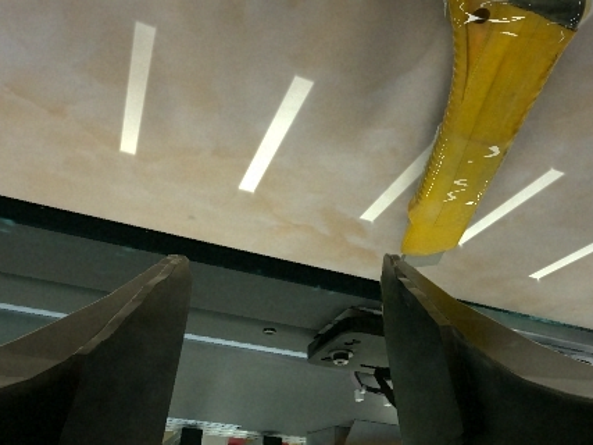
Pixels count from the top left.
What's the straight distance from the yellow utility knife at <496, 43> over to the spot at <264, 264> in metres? 0.171
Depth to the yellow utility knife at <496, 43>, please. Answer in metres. 0.116
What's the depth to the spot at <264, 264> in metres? 0.257
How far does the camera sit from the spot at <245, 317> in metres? 0.306
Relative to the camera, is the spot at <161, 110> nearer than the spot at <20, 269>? yes
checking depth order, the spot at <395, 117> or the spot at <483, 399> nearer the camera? spot at <483, 399>
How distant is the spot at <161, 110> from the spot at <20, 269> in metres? 0.163
